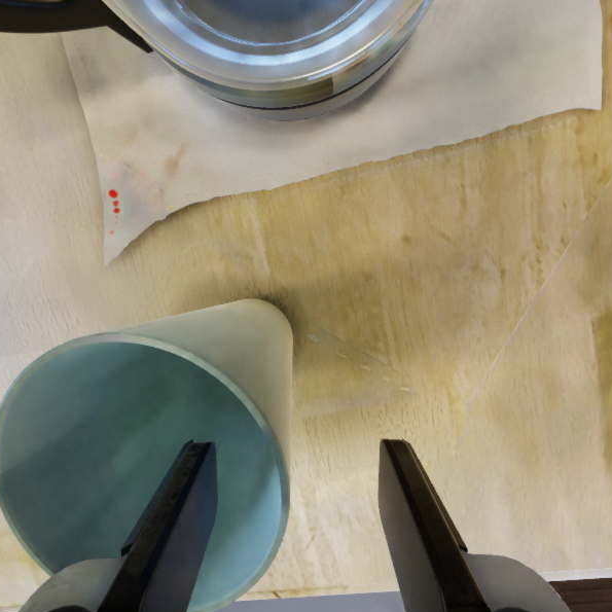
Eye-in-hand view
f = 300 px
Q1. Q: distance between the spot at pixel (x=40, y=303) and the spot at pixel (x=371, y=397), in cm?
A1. ~24.6 centimetres

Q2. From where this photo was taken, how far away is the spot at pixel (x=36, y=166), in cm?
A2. ~19.8 centimetres

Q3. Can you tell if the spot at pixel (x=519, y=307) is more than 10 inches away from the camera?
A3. no

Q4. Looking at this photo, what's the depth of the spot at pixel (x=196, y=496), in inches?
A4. ~2.8 inches

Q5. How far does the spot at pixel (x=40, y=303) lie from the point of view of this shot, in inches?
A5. ~8.7 inches

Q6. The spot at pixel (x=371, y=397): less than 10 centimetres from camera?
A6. no

